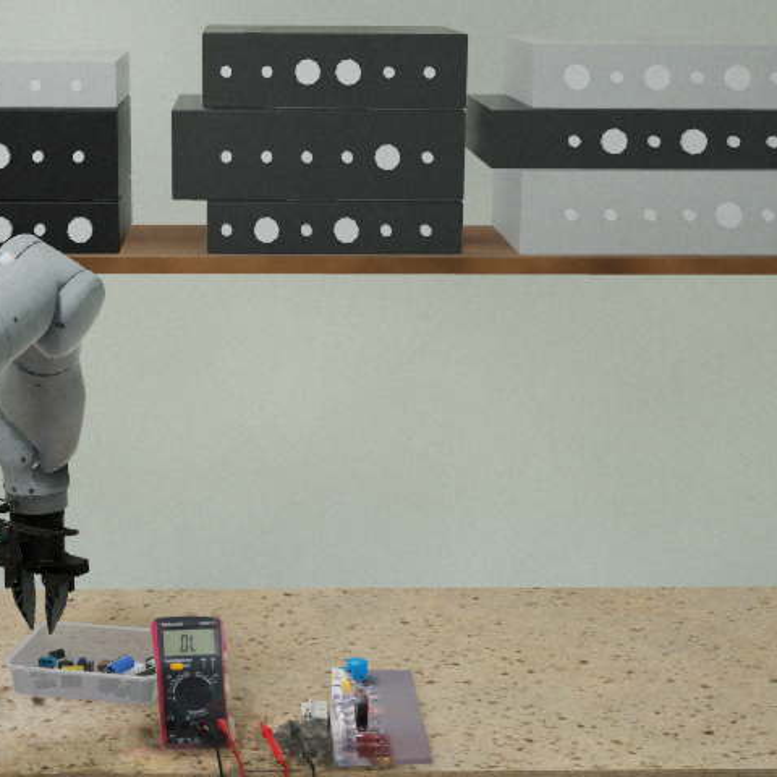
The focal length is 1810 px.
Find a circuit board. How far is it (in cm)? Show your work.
Position in the image: (365, 717)
Edge pixels: (330, 712), (420, 709)
Size in pixels = √((420 - 330)² + (712 - 709)²) = 90 px
Physical size ≈ 11.6 cm
Depth = focal length · physical size / size in pixels = 1810 · 11.6 / 90 = 233.3 cm
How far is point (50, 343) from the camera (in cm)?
191.5
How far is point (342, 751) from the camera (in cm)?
209.6
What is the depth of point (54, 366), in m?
2.03
